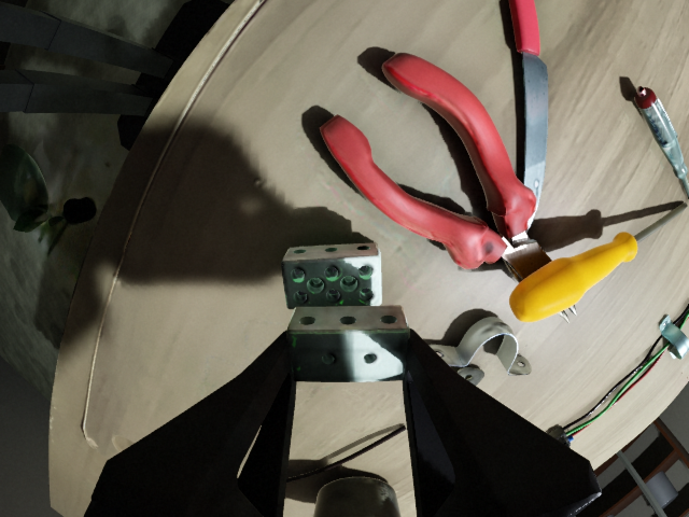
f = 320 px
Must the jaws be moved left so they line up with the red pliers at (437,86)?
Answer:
No
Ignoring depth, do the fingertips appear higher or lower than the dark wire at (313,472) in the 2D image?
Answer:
In the 2D image, the fingertips appear higher than the dark wire at (313,472).
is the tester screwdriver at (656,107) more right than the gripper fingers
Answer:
Yes
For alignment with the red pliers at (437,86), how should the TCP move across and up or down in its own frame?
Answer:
The in-plane displacement from the gripper axis to the red pliers at (437,86) amounts to 33 millimeters right and 83 millimeters up.
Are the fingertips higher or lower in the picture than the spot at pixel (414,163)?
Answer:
In the picture, the fingertips appear lower than the spot at pixel (414,163).
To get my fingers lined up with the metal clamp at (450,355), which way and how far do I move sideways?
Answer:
The side offset from the fingertips to the metal clamp at (450,355) works out to 55 millimeters right.
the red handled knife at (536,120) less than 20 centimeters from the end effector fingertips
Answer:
Yes
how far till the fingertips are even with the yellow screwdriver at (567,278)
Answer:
The approach depth from the fingertips to the yellow screwdriver at (567,278) is about 17 millimeters.
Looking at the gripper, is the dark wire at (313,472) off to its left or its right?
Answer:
With respect to the fingers, the dark wire at (313,472) is located on the left.
